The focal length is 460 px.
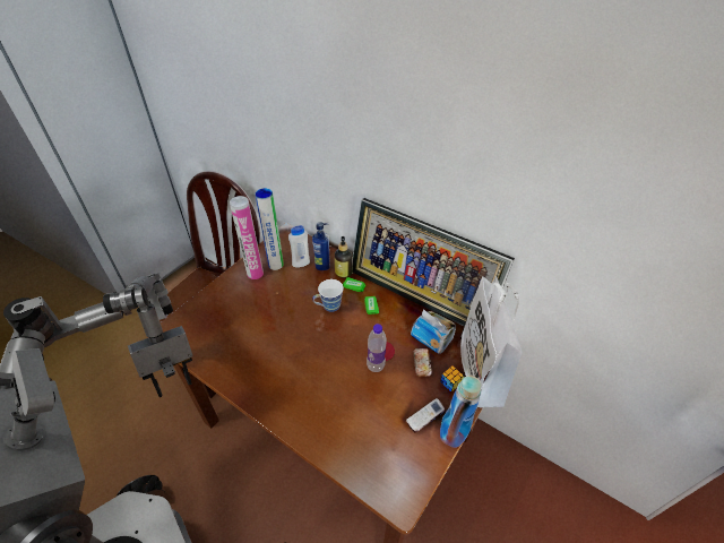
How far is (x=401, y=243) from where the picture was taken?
5.829 ft

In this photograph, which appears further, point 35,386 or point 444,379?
point 444,379

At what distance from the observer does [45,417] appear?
1.02m

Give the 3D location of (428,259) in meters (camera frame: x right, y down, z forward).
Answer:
(0.252, -0.045, 1.740)

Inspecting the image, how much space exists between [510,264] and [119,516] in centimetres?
169.3

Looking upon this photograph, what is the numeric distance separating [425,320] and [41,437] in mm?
1173

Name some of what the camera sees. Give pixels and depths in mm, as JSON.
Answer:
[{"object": "blue patterned mug", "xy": [334, 294], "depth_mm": 1834}, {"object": "white lotion bottle", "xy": [298, 241], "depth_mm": 1880}, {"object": "white paper gift bag", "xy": [488, 358], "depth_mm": 1364}, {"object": "white remote control", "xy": [429, 413], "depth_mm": 1498}, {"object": "blue detergent jug", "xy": [454, 422], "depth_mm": 1337}]

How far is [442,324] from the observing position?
167.0 centimetres

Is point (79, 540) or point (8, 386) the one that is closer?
point (79, 540)

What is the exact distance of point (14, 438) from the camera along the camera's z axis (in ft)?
3.10

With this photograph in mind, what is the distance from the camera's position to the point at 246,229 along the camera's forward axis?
172.6cm

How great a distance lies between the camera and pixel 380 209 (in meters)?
1.74

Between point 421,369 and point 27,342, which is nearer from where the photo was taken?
point 27,342

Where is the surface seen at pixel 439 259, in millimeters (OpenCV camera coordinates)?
(291, -45, 1713)

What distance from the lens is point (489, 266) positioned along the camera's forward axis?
1614mm

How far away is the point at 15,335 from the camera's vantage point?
120.3 cm

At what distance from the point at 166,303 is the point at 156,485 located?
999 mm

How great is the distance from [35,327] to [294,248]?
3.057 ft
